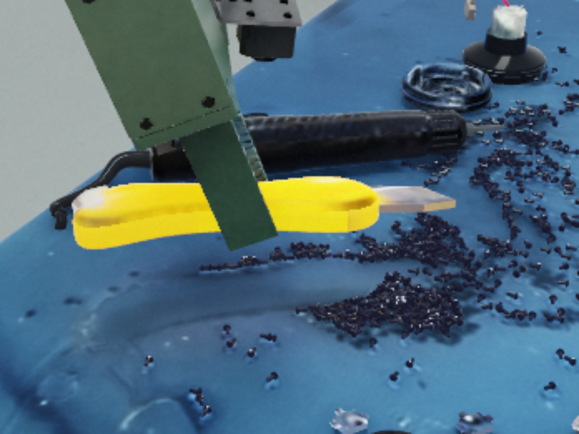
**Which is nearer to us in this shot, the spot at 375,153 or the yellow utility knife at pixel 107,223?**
the yellow utility knife at pixel 107,223

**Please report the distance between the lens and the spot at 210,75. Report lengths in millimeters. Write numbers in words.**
four hundred thirty-six millimetres

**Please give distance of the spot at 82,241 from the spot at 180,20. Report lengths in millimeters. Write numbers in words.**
one hundred fifty-four millimetres

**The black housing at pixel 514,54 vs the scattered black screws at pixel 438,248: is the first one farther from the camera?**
yes

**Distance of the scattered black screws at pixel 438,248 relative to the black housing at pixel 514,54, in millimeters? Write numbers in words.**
two hundred sixty-three millimetres

